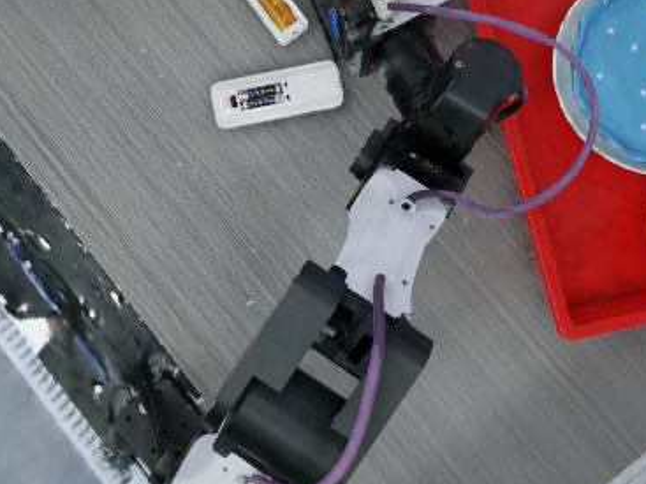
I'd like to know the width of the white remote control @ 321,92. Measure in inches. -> 1.9
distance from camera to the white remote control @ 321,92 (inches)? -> 37.4
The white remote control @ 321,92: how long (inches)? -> 5.2
